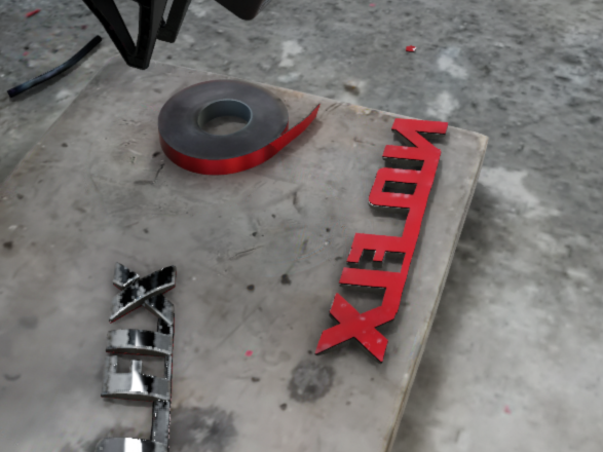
Q: Compute the depth of the tape roll at pixel [267, 106] in camera coordinates. (in centimeters)
A: Approx. 67.5 cm
Q: Which lies at the greater depth: point [181, 398] or point [296, 121]?
A: Point [296, 121]
Q: If I'm looking through this camera, how far away is the thin black stick at pixel [92, 43]? (in centimeters)
A: Approx. 81.2 cm
Q: Tell me how far into the scene the red letter word at pixel [350, 325] sits, measured from the camera. (in centimeters)
A: Approx. 54.1 cm
Q: So how far is the red letter word at pixel [350, 325] from the tape roll at pixel [267, 106]? (in centimeters)
A: Approx. 19.9 cm
Q: Does the silver letter strip at pixel [153, 450] fall at a range of less than 30 cm from the camera? Answer yes or no.
A: No
Q: What's the depth of point [455, 302] in this frame? (in centimeters)
A: Approx. 61.7 cm
